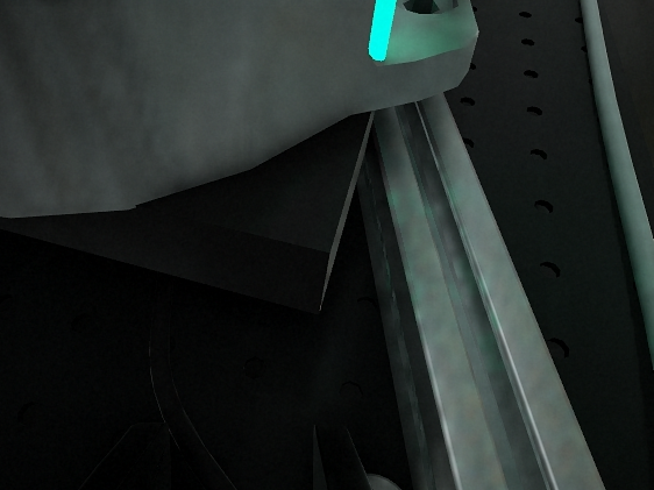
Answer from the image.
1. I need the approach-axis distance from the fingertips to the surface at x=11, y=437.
1.1 cm
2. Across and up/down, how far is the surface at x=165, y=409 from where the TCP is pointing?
1.8 cm to the left / 0.9 cm up
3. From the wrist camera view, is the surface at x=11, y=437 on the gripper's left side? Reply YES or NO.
YES
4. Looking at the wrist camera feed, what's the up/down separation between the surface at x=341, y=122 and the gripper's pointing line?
7.4 cm up
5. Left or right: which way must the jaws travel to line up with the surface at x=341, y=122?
right
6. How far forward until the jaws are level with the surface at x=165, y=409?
0.7 cm
